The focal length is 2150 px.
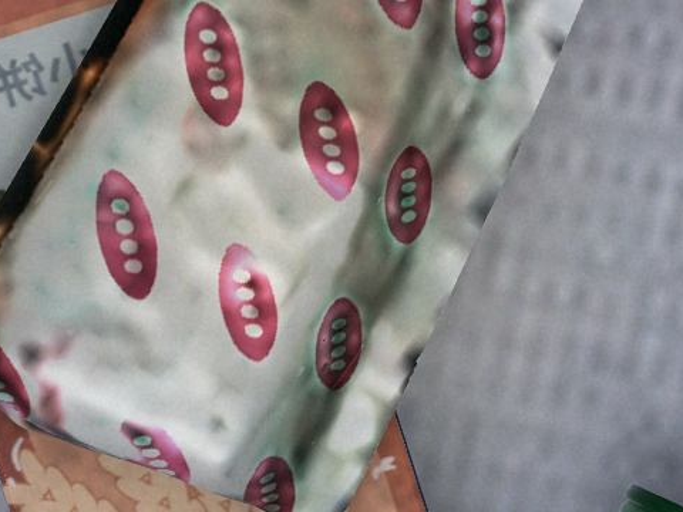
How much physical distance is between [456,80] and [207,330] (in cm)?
8.1

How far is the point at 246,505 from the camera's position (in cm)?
49.5

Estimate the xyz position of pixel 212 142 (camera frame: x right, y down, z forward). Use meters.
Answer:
(-0.028, -0.025, 0.467)

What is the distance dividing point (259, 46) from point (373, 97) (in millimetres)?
27

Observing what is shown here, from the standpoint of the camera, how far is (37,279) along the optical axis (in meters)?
0.461

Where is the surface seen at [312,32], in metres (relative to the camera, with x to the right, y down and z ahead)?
(-0.006, -0.049, 0.471)

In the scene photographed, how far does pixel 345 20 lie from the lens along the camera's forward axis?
1.549ft

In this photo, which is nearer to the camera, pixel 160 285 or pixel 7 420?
pixel 160 285

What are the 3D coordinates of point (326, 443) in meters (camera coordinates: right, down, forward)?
(-0.003, 0.042, 0.489)

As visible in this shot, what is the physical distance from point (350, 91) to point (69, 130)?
0.205 ft

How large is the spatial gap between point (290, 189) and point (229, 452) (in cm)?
5.9

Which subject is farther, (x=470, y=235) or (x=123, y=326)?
(x=470, y=235)

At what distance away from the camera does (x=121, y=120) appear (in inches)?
18.43

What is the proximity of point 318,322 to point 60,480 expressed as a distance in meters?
0.073

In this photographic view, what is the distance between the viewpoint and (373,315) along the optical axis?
19.16 inches

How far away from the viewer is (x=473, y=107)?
0.489 meters

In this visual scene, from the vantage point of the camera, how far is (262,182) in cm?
46.7

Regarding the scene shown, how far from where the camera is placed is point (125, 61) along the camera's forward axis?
0.473m

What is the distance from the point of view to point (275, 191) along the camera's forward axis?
0.467 meters

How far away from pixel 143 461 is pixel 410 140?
0.301 ft
